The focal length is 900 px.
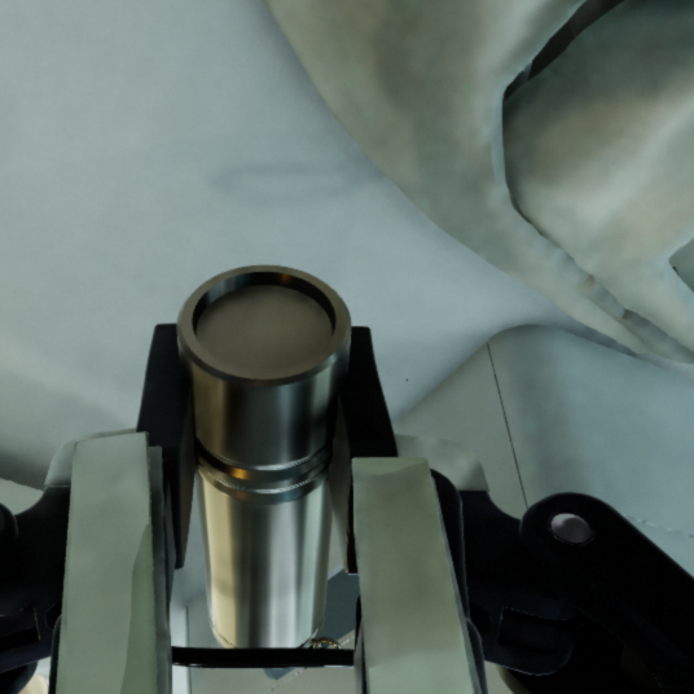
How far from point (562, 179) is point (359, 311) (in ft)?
0.37

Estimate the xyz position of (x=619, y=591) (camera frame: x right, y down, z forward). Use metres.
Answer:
(0.030, 0.027, 0.109)

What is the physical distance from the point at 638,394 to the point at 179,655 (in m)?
0.21

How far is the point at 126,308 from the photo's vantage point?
0.989 feet

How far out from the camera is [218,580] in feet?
0.57

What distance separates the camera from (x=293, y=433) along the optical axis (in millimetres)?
137

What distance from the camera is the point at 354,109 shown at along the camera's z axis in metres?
0.22

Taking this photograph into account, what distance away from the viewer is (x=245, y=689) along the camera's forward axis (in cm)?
41.6

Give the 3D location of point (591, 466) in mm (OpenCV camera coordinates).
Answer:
(74, 36, 294)

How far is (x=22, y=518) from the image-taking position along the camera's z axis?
11.7 cm

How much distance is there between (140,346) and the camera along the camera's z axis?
317mm

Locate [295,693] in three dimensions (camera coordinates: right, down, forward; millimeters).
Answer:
(-23, 140, 382)

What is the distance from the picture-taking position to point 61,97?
0.23 m

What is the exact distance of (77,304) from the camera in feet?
0.98
